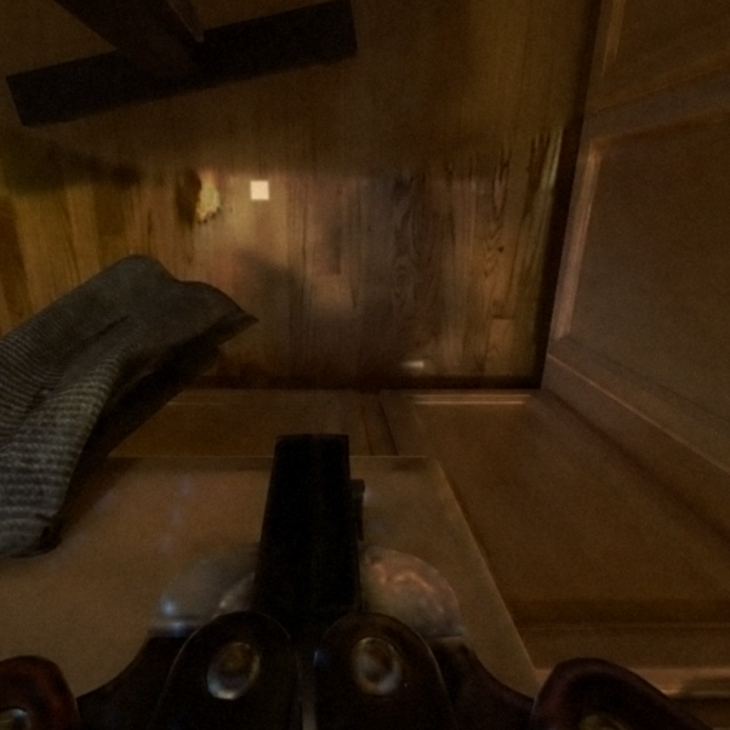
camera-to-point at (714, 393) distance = 54.2 cm
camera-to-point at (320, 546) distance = 5.7 cm
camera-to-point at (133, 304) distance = 33.4 cm
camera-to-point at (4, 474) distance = 15.1 cm
